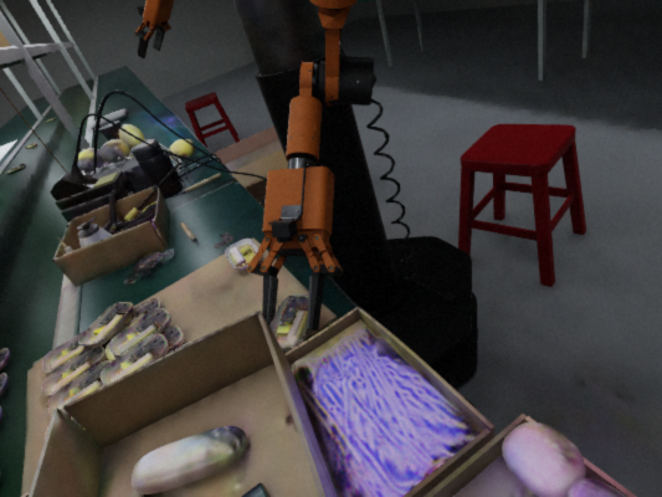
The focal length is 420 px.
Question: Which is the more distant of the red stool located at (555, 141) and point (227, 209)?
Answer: red stool located at (555, 141)

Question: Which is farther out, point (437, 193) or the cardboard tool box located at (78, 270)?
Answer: point (437, 193)

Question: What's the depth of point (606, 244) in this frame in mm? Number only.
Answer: 1519

